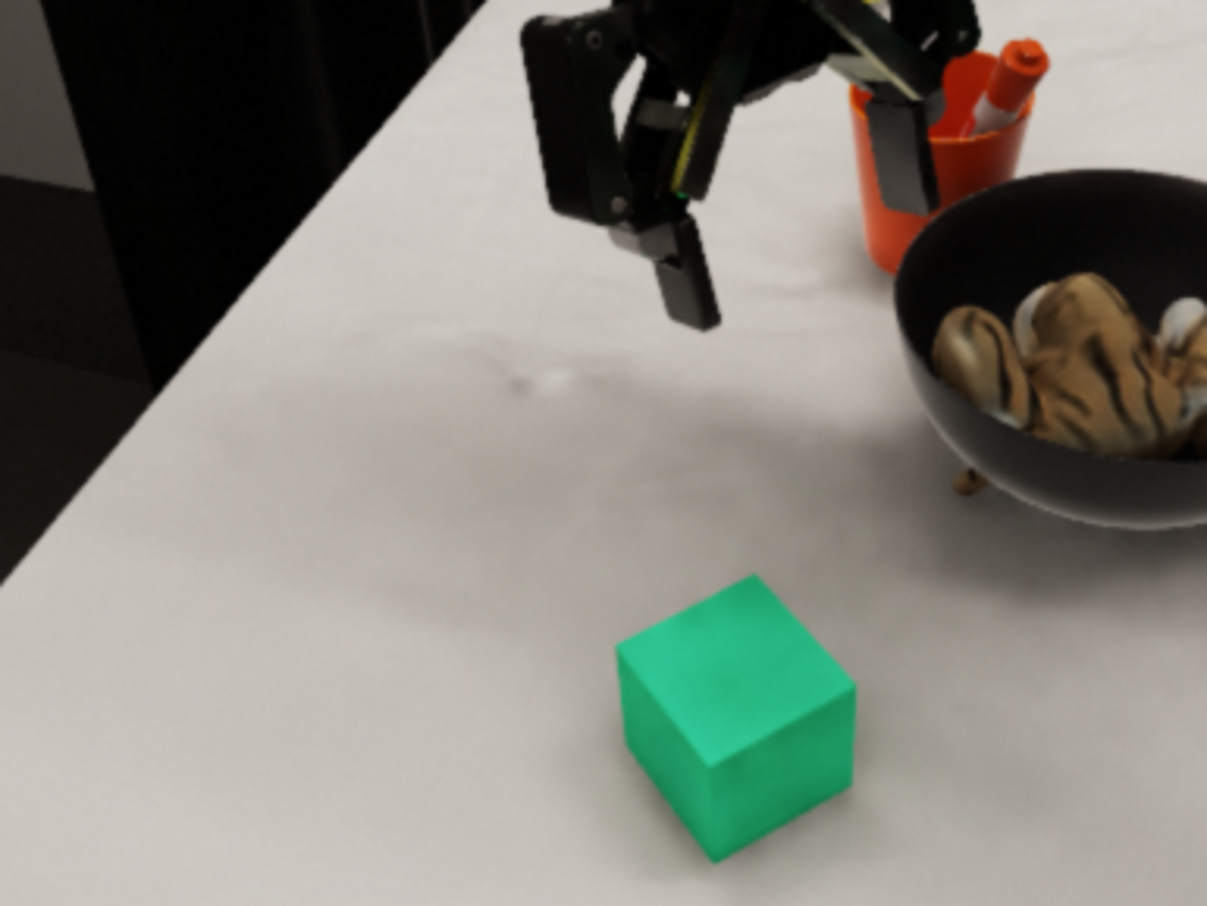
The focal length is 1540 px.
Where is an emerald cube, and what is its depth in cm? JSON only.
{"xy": [732, 659], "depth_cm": 47.4}
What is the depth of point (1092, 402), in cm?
53.8
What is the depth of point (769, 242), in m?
0.722
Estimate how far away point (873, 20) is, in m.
0.456
